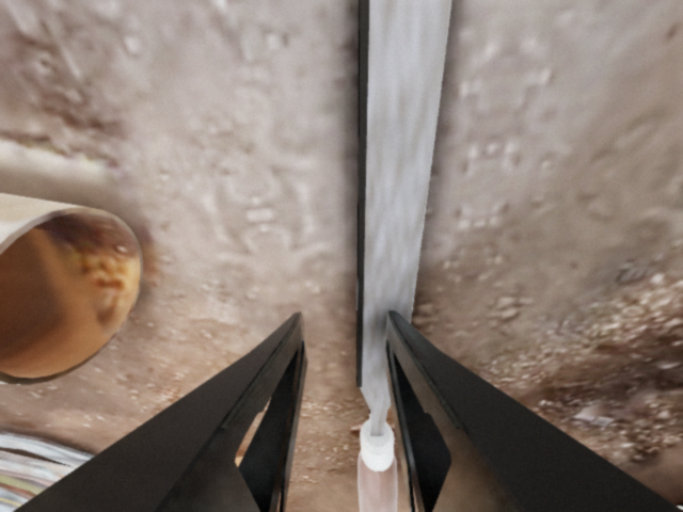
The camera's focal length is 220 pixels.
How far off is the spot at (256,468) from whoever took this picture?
6.8 cm.
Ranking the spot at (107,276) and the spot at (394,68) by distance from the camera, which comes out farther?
The spot at (107,276).
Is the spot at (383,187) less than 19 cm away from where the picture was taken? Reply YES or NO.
YES.
